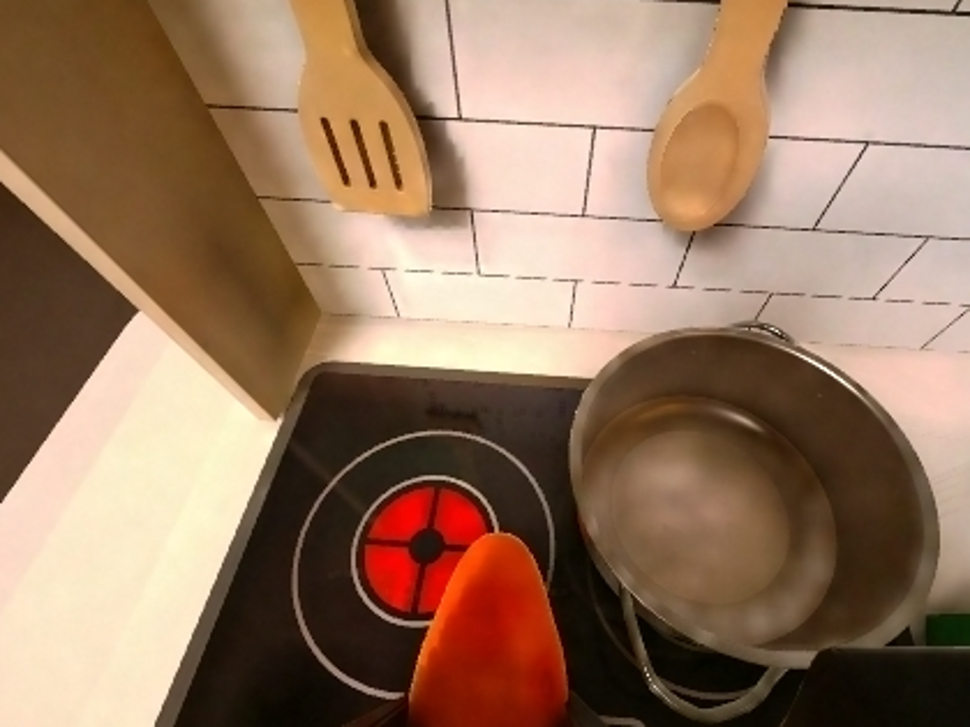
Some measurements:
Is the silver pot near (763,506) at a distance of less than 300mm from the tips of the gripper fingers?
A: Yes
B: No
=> A: Yes
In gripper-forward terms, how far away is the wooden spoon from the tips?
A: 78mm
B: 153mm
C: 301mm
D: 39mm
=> A: 78mm
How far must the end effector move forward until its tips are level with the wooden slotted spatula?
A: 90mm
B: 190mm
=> A: 90mm
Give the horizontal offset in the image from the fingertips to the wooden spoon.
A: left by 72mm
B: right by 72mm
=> B: right by 72mm
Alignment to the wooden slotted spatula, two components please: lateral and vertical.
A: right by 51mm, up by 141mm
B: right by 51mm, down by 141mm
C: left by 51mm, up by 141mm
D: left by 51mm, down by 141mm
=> C: left by 51mm, up by 141mm
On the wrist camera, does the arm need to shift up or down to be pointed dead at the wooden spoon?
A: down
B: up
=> B: up
